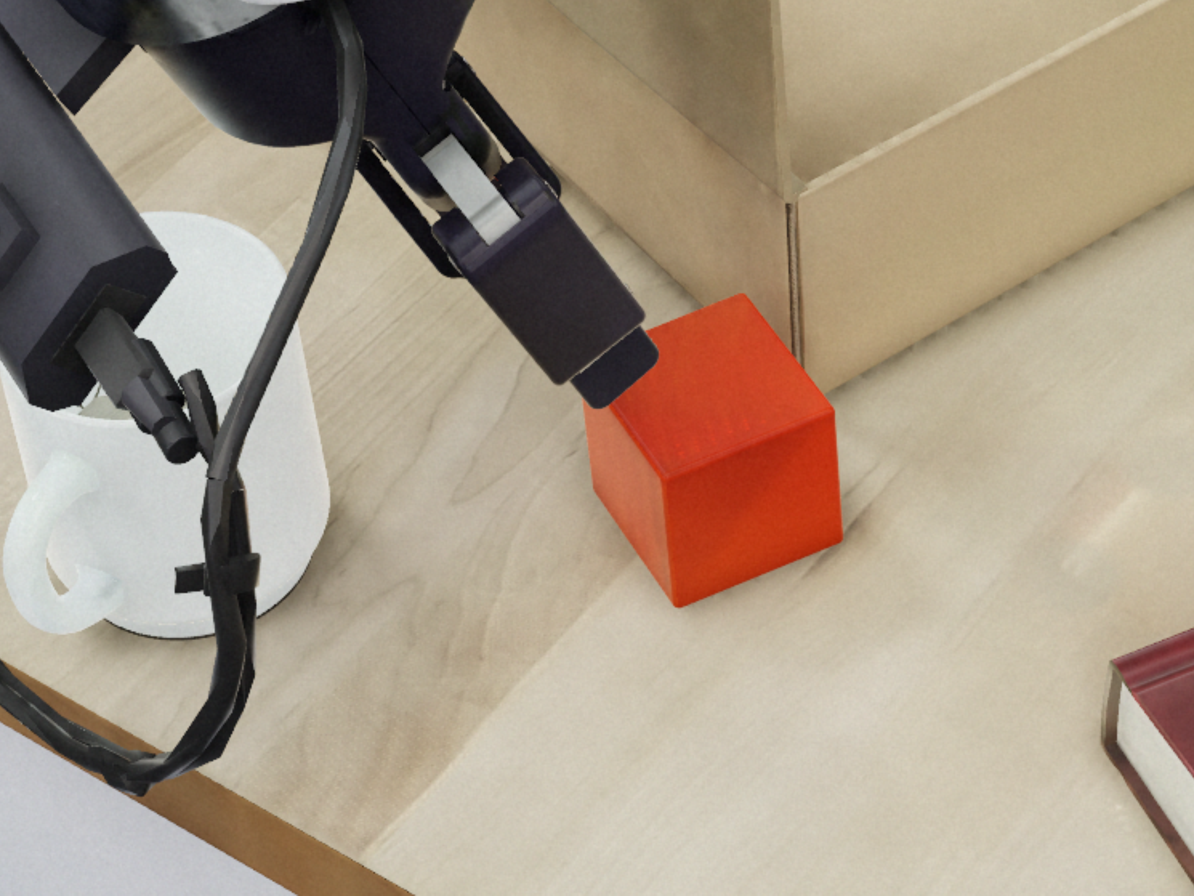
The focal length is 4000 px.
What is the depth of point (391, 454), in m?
1.111
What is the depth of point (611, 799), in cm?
101.8
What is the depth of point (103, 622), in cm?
108.0
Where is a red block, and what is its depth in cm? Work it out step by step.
Location: (699, 430)
Edge pixels: (662, 323), (764, 573)
Size in the image = √((764 - 662)² + (573 - 323)²) = 270 px
Physical size ≈ 7.2 cm
Distance from the camera = focal length · physical size / size in the image = 4000 · 7.2 / 270 = 106.7 cm
